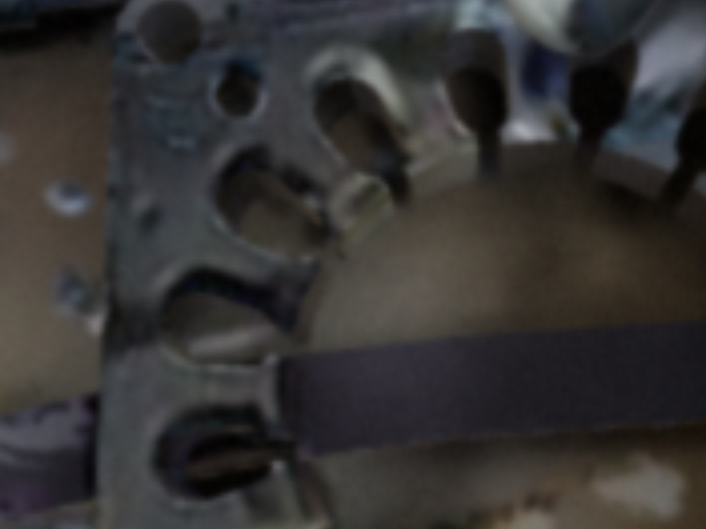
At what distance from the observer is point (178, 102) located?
126 mm

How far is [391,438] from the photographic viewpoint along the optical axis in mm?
131

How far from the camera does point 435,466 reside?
5.41 inches

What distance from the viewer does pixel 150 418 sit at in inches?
4.78

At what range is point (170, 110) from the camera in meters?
0.125

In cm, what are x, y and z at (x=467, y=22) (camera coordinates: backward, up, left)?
(-12.4, 2.1, -1.0)

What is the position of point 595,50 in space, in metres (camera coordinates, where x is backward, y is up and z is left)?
(-0.115, 0.018, -0.020)

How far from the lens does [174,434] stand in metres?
0.121

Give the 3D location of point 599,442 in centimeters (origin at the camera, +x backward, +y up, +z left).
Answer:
(-13.6, -1.7, -2.4)

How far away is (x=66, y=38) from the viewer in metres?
0.147

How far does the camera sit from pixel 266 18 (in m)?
0.126

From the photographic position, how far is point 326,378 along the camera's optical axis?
0.132 m
